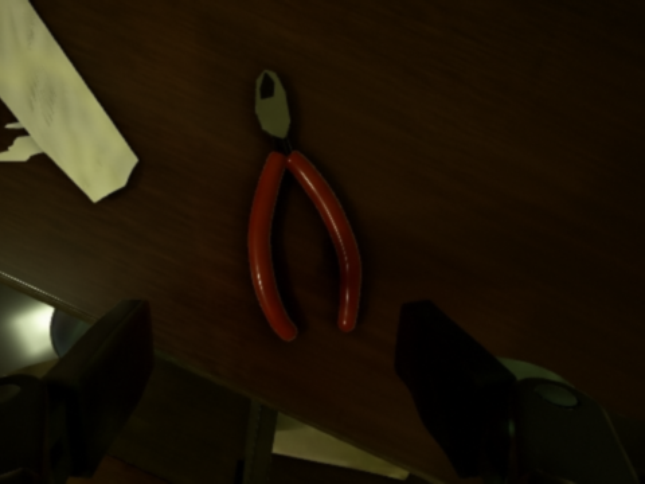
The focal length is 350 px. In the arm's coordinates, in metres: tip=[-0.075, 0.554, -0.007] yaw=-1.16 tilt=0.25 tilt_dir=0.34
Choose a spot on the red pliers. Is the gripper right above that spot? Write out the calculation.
Red pliers: pixel (336, 223)
Spot straight below the gripper: (272, 296)
Error right in the image: about 0.030 m
Error up in the image: about 0.033 m
Image right, in the arm's axes = (cos(yaw), sin(yaw)) = (cos(-1.16), sin(-1.16)) = (0.399, -0.917)
Image up, in the arm's axes = (-sin(yaw), cos(yaw)) = (0.917, 0.399)
Move = error right * image right + error up * image up = 0.030 * (0.399, -0.917) + 0.033 * (0.917, 0.399) = (0.042, -0.014) m
Target = tip + move = (-0.075, 0.554) + (0.042, -0.014) = (-0.033, 0.540) m
Distance to move = sqrt(0.042^2 + (-0.014)^2) = 0.044 m
Lined up (within 0.02 m)? 0.044 >= 0.02, so no
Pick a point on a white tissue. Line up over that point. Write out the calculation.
White tissue: pixel (19, 59)
Spot straight below the gripper: (272, 296)
Error right in the image: about -0.117 m
Error up in the image: about 0.109 m
Image right, in the arm's axes = (cos(yaw), sin(yaw)) = (cos(-1.16), sin(-1.16)) = (0.399, -0.917)
Image up, in the arm's axes = (-sin(yaw), cos(yaw)) = (0.917, 0.399)
Move = error right * image right + error up * image up = -0.117 * (0.399, -0.917) + 0.109 * (0.917, 0.399) = (0.053, 0.151) m
Target = tip + move = (-0.075, 0.554) + (0.053, 0.151) = (-0.022, 0.705) m
Distance to move = sqrt(0.053^2 + 0.151^2) = 0.160 m
Lined up to begin with (within 0.02 m)? 0.160 >= 0.02, so no
